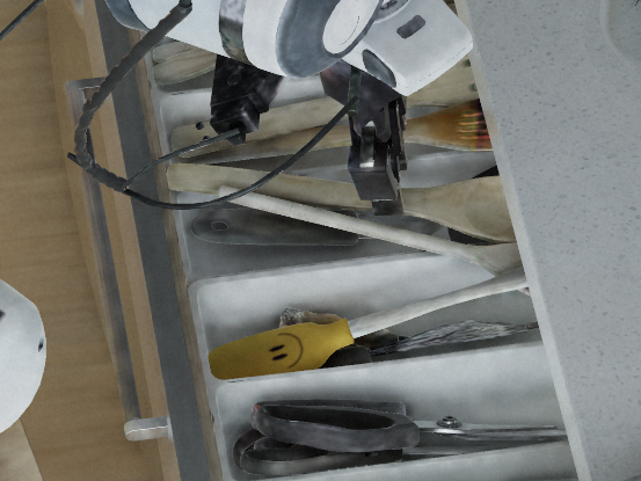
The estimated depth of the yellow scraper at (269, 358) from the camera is 2.93 meters.
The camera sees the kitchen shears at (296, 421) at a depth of 2.86 meters.
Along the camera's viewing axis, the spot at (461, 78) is 3.08 meters out.
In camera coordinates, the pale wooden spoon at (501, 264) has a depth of 2.95 meters.
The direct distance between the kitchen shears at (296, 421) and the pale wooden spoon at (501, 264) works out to 0.20 meters.
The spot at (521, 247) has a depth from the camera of 2.87 meters.
